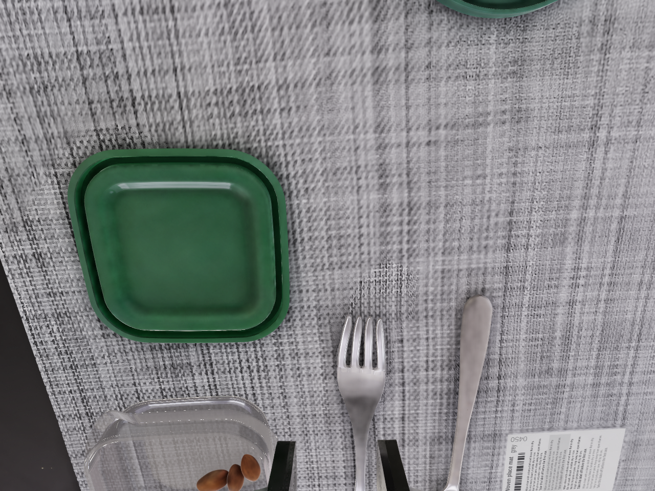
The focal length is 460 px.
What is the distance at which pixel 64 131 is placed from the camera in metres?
0.186

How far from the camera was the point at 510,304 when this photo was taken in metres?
0.216

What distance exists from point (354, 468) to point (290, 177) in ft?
0.542

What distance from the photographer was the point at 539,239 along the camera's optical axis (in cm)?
20.4

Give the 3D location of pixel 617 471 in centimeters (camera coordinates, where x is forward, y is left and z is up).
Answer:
(25.3, -15.9, -12.4)

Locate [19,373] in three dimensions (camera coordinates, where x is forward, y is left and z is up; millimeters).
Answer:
(231, 154, -64)

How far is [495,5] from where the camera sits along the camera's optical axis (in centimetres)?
16.8

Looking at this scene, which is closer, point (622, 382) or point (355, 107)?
point (355, 107)

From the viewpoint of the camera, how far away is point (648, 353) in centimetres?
22.5

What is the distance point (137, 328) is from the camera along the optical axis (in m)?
0.212

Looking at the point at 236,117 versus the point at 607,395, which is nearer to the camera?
the point at 236,117

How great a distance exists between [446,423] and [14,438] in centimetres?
22.9

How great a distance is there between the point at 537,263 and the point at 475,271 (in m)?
0.028

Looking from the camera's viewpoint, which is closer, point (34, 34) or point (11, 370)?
point (34, 34)

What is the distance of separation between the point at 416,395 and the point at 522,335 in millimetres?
60

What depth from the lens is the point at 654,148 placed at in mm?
189

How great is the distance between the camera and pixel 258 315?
21.0cm
